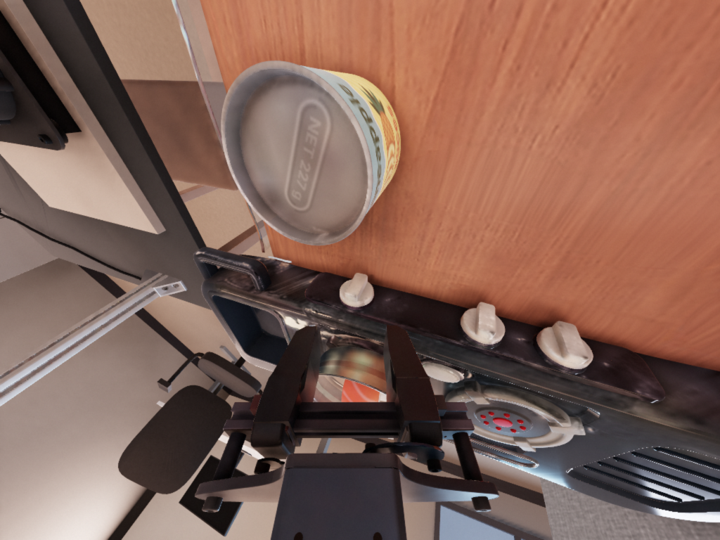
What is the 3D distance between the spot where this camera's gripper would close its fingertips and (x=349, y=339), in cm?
5.1

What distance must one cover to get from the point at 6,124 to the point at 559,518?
73.7 centimetres

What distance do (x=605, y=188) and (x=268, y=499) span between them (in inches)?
7.48

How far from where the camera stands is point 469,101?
0.099m

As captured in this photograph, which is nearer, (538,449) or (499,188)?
(499,188)

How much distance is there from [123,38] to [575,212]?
1520 millimetres

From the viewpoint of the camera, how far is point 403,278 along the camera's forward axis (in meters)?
0.174

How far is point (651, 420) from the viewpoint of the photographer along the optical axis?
0.120m

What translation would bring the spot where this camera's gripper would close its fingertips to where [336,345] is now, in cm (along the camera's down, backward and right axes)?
(2.2, -5.1, -1.5)

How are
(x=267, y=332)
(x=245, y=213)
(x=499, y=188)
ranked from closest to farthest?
1. (x=499, y=188)
2. (x=267, y=332)
3. (x=245, y=213)

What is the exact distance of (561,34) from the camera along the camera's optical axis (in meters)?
0.080

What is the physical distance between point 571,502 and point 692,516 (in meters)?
0.182

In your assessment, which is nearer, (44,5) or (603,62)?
(603,62)

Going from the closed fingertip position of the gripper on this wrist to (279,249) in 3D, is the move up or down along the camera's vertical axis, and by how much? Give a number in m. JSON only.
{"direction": "up", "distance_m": 0.059}

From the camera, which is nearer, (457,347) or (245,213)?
(457,347)

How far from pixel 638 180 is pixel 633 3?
6.4 cm

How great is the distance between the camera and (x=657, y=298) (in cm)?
12.3

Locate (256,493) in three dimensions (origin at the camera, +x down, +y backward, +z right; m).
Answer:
(0.073, -0.071, -0.034)

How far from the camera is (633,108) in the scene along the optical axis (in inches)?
3.34

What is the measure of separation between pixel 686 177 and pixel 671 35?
2.15 inches

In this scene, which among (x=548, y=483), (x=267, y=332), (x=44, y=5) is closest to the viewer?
(x=44, y=5)

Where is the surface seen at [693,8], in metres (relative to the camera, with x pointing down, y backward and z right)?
(-0.083, -0.069, 0.105)

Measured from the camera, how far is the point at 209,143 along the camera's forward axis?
393mm

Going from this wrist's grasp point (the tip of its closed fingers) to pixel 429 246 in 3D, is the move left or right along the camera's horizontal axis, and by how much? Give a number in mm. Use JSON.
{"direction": "right", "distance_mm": 53}

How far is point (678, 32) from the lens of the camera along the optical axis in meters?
0.072

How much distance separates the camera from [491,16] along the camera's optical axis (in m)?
0.083

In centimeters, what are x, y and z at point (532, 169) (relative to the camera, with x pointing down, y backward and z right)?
(-4.9, -10.6, 8.4)
